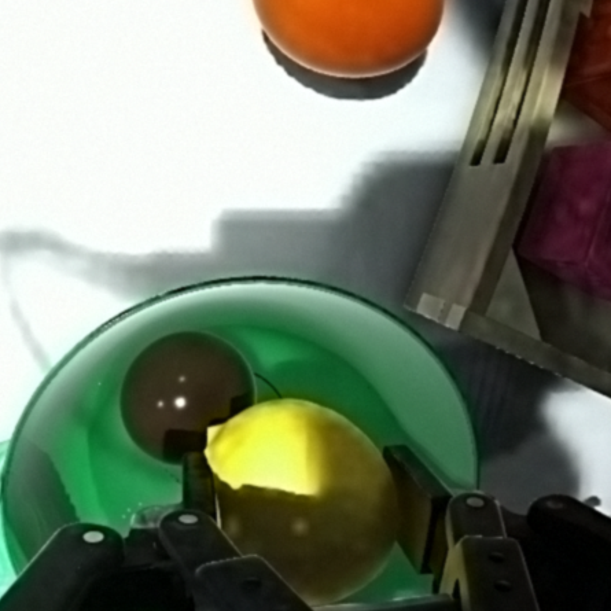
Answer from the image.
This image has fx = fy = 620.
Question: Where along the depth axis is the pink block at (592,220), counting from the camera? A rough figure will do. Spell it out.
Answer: twenty-three centimetres

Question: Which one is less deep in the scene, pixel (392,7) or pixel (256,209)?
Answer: pixel (392,7)

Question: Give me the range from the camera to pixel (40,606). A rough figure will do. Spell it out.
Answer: eight centimetres

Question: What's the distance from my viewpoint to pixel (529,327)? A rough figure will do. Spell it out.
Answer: twenty-two centimetres

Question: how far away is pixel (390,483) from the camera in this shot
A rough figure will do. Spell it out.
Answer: sixteen centimetres

